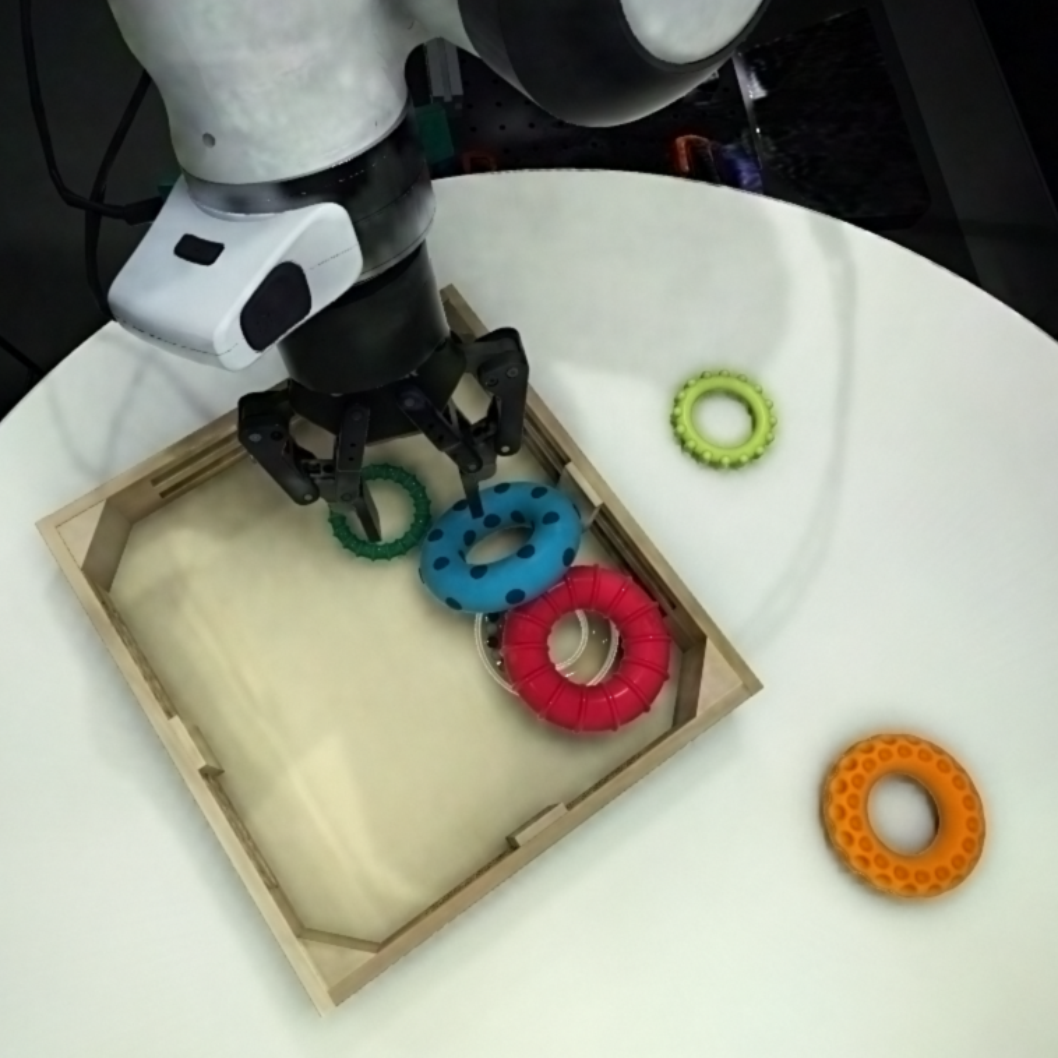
[request] will need to grip the light green ring at pixel (694, 392), how wide is it
In millimeters, please. Return JSON.
[reply] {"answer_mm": 62}
[request] Could you tell me the width of the orange ring at pixel (896, 871)? In millimeters, please. Return JSON.
[reply] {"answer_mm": 86}
[request] How far does the orange ring at pixel (896, 871) lie from the point of view of this shot? In millimeters, please. Return JSON.
[reply] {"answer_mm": 512}
